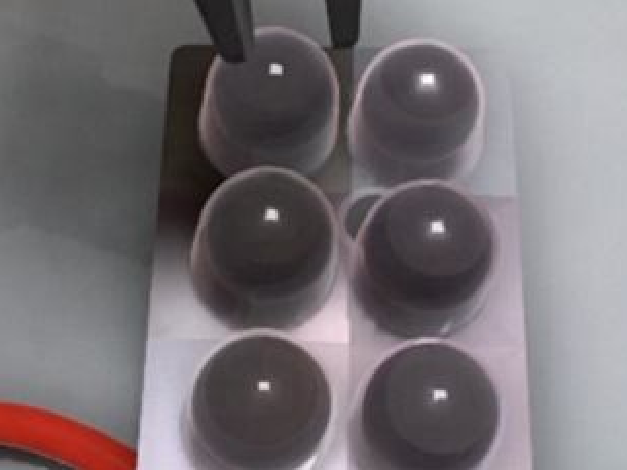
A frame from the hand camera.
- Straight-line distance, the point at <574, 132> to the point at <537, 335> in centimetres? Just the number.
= 5.3
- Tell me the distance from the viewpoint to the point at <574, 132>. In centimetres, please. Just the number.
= 21.7
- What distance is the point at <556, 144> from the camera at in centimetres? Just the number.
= 21.5
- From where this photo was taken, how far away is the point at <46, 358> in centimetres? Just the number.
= 19.1
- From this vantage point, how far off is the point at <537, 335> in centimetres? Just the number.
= 19.0
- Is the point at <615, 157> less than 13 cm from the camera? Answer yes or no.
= No.
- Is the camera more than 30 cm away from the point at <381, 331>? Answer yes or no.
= No.
